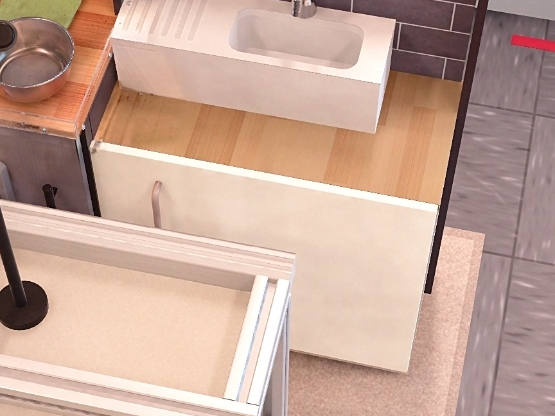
Query: Determine whether pixel column 480, row 276 or pixel column 168, row 341 is closer to the camera.
[A] pixel column 168, row 341
[B] pixel column 480, row 276
Result: A
Query: Judging from the image, how far is pixel column 275, row 409 from pixel column 453, row 185?
[A] 0.31 meters
[B] 0.66 meters
Result: B
Query: How far would I have to move to get from pixel column 223, row 199 to pixel column 480, row 276 in a straight line?
[A] 0.99 meters
[B] 0.56 meters
Result: B
Query: In three-dimensional space, how far apart are pixel column 273, row 247 and pixel column 272, row 391?
[A] 0.21 meters
[B] 0.39 meters
Result: A
Query: Which is at less depth: pixel column 453, row 185 or pixel column 273, row 247?
[A] pixel column 273, row 247
[B] pixel column 453, row 185
Result: A
Query: Let me know the depth of pixel column 272, row 391.
[A] 3.18 meters
[B] 1.62 meters
Result: B
